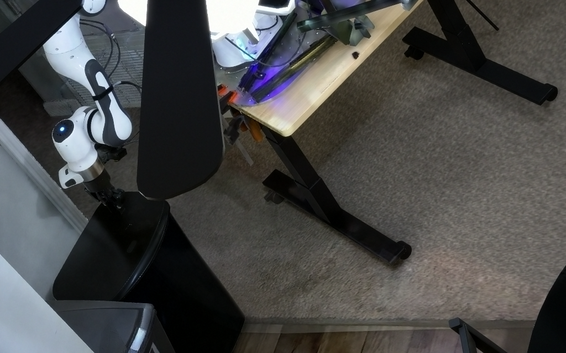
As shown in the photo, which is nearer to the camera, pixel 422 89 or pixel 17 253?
pixel 17 253

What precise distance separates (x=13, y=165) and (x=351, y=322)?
112.9cm

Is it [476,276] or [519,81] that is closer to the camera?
[476,276]

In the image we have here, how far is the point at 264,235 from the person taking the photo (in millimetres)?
5058

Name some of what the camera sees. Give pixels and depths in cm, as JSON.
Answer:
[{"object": "dining chair", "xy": [485, 345], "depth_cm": 331.8}, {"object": "bar clamp", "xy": [231, 133], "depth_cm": 437.3}]

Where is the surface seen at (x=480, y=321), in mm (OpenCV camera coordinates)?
(576, 423, 4416)

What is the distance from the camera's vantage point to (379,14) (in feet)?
14.180

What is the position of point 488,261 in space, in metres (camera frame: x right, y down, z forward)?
(0.617, 0.256, 4.543)

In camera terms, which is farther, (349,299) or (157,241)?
(349,299)

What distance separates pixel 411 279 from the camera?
15.209 ft

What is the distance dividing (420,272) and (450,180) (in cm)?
36.1

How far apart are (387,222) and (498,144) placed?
0.433 metres

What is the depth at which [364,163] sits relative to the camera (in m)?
5.063

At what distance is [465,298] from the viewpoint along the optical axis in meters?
4.497

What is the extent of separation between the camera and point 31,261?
4.547 meters

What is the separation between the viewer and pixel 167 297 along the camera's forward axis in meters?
4.454

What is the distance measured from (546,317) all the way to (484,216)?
1341mm

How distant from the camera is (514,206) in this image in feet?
15.223
